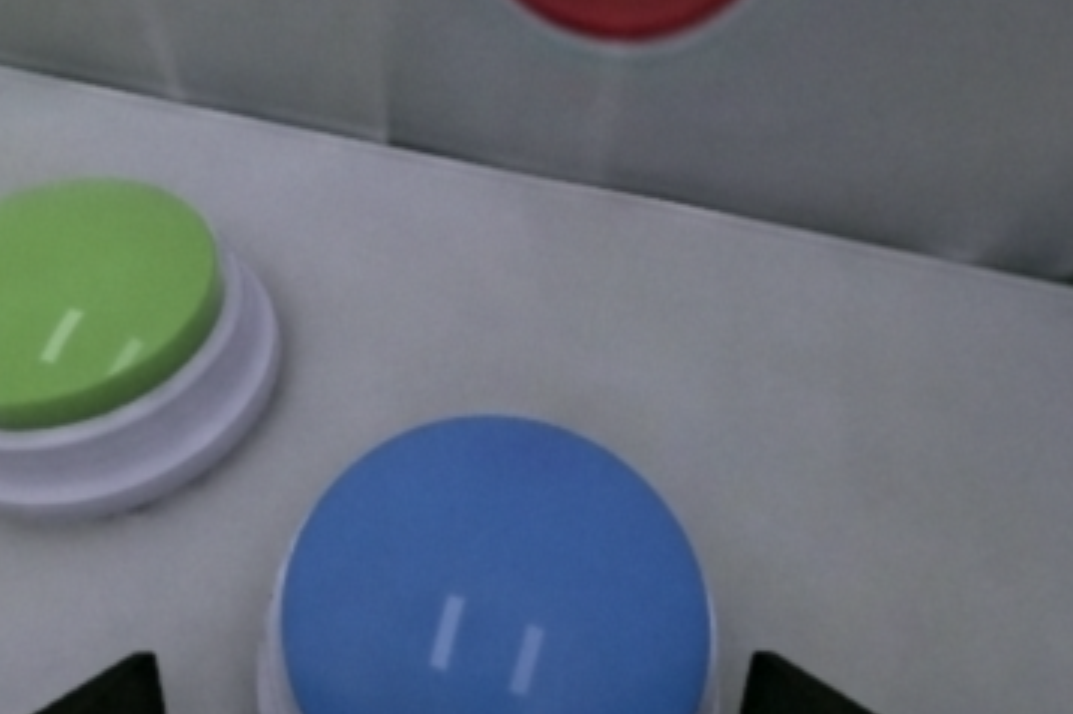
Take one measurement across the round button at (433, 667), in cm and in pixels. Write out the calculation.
True span ≈ 7.4 cm
Edge pixels: (258, 667), (719, 667)
Apparent span = 719 - 258 = 461 px
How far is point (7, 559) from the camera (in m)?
0.157
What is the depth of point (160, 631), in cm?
14.8
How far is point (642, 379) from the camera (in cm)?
18.9
